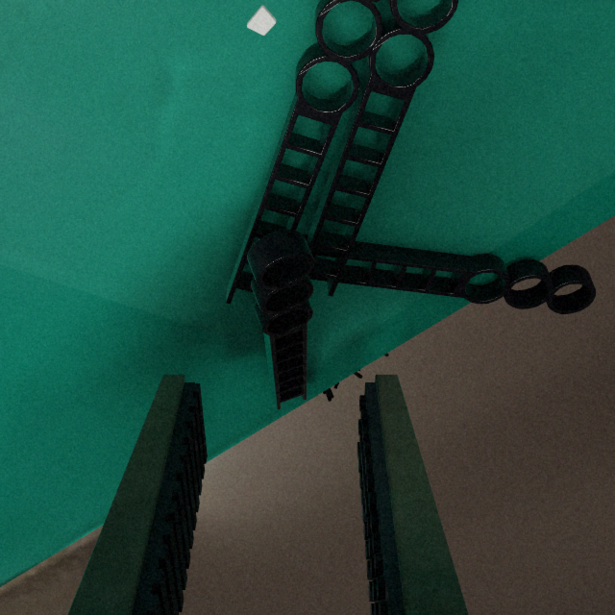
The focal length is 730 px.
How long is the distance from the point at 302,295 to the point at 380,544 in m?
0.043

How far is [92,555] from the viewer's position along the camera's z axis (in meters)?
0.104

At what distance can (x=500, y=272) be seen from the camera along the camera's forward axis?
142 millimetres

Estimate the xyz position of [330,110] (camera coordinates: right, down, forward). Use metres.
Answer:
(0.004, -0.031, 0.113)

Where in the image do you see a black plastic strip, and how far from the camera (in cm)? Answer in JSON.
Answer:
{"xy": [269, 258], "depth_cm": 11.0}

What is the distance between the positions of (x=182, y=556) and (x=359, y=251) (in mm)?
64

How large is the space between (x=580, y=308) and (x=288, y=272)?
67 mm

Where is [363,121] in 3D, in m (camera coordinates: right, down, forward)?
(0.009, -0.029, 0.114)

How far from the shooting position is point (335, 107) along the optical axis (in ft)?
0.373

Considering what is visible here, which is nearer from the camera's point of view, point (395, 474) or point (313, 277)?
point (395, 474)

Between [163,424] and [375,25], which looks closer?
[375,25]

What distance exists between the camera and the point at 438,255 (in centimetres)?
14.3

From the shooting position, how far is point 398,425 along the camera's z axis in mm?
127

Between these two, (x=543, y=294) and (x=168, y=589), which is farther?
(x=543, y=294)

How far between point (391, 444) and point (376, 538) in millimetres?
18

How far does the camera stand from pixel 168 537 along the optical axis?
0.108m

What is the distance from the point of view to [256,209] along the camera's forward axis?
0.127m

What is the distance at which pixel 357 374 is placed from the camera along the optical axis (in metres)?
0.932
